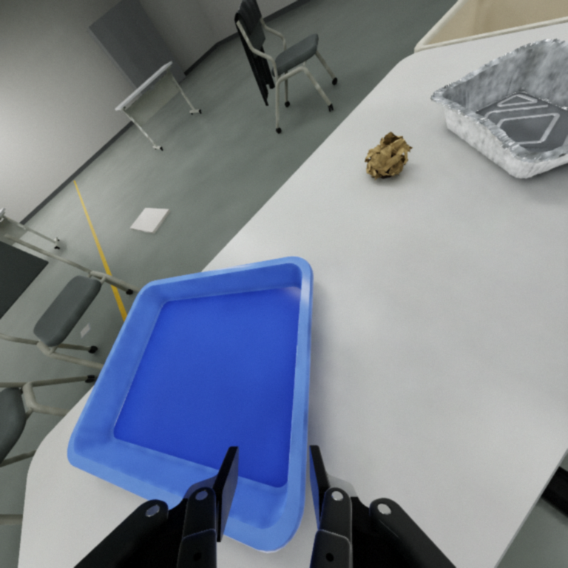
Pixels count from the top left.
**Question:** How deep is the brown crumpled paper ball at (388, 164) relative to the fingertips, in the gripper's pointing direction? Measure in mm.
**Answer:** That'd be 146 millimetres.

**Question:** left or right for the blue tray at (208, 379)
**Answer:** Left.

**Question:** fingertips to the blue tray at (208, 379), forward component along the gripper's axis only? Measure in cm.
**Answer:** 17.6 centimetres.

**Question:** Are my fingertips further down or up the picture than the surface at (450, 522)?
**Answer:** In the picture, the fingertips appear further up.

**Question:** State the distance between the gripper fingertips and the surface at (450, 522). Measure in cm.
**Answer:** The fingertips are 15.7 centimetres from the surface at (450, 522).

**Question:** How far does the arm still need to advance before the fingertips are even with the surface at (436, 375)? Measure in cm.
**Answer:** The surface at (436, 375): 6.8 centimetres.

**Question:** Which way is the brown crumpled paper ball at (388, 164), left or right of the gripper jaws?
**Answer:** It's right for the brown crumpled paper ball at (388, 164).

